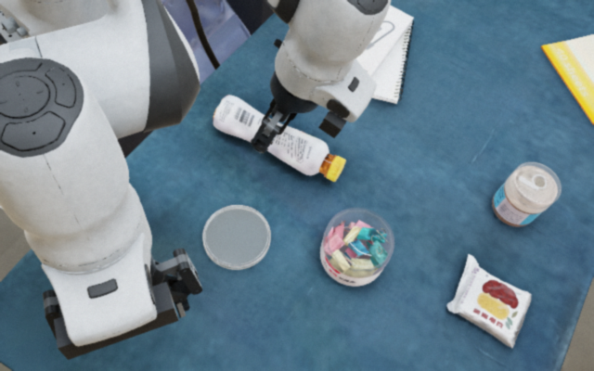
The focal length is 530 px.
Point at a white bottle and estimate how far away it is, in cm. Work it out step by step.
Pixel: (306, 151)
Opposite edges: (294, 167), (310, 135)
Size in the image = √((310 − 294)² + (167 − 135)²) = 36 px
Actual size ≈ 5.6 cm
Distance = focal length × actual size ÷ size in the image = 530 × 5.6 ÷ 36 = 82.4 cm
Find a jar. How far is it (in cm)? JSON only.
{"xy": [503, 203], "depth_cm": 80.6}
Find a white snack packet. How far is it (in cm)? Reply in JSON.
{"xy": [499, 320], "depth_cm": 72.9}
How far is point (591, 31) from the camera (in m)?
1.068
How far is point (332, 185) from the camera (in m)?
0.841
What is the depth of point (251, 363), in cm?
69.8
